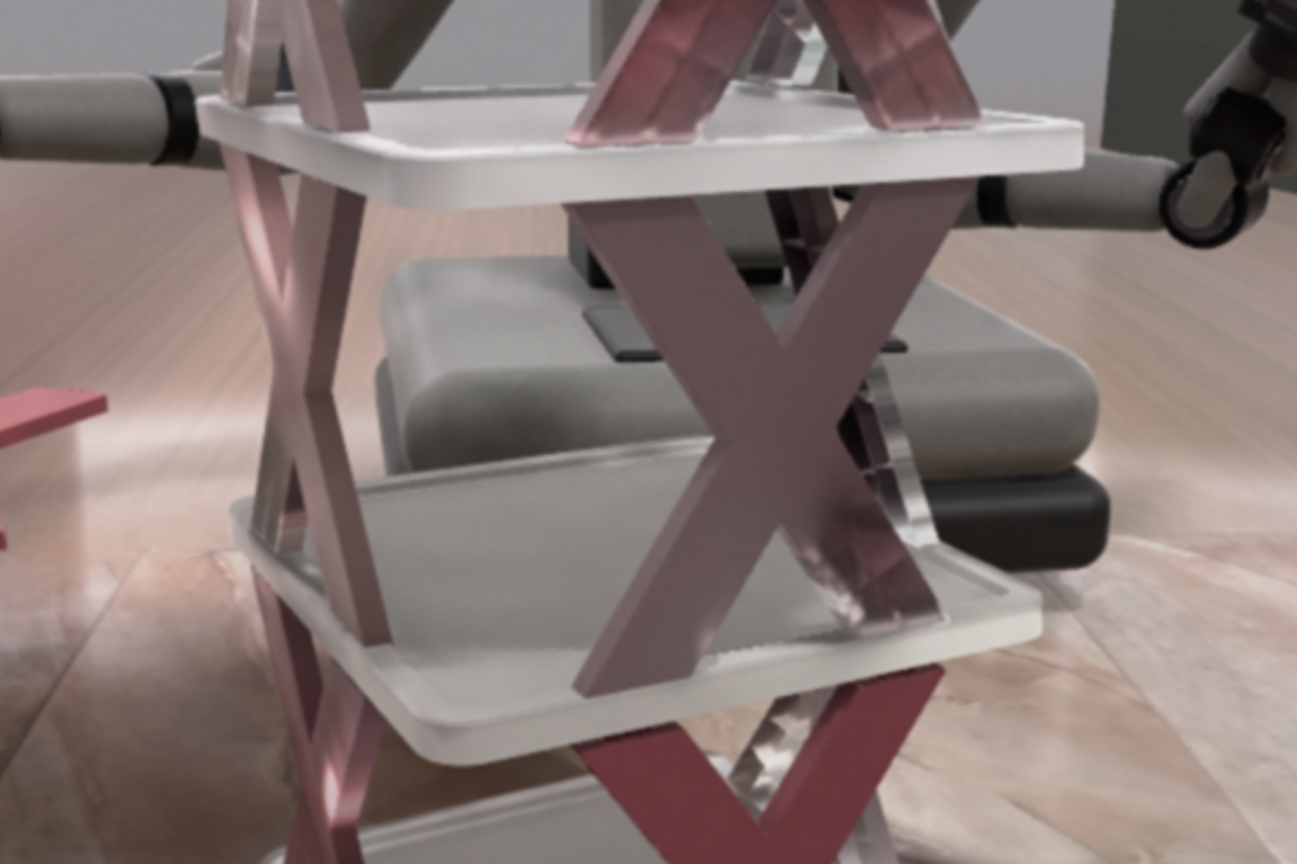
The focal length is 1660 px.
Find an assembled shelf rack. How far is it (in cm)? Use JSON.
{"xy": [815, 557], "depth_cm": 59.4}
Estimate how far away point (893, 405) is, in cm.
73.1
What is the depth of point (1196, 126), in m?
1.147
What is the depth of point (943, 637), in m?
0.633
